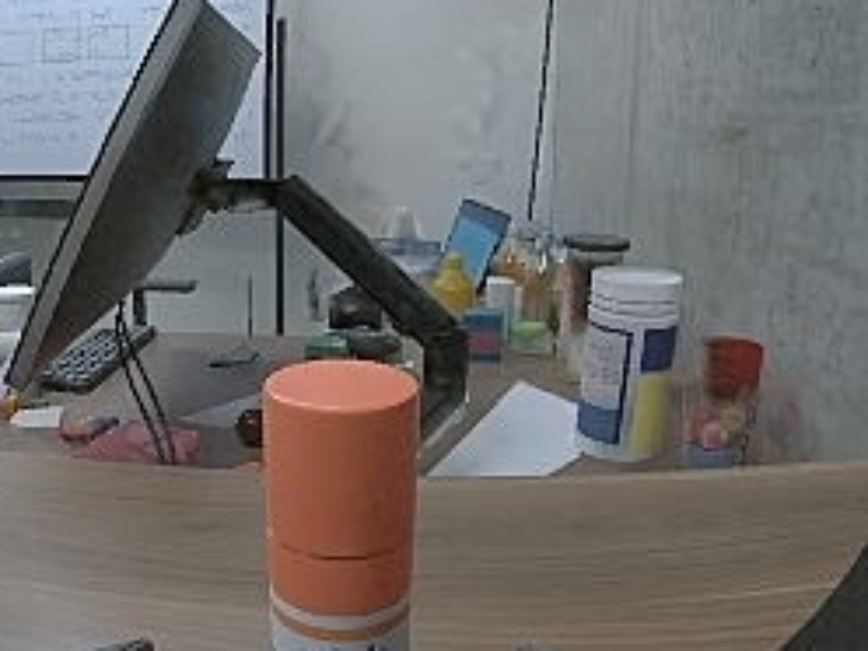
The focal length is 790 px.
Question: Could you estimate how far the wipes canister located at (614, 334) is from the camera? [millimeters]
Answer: 824mm

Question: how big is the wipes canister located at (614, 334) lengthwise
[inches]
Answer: 8.7in

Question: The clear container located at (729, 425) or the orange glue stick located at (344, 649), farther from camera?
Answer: the clear container

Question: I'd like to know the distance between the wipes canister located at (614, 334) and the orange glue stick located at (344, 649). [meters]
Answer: 0.752m

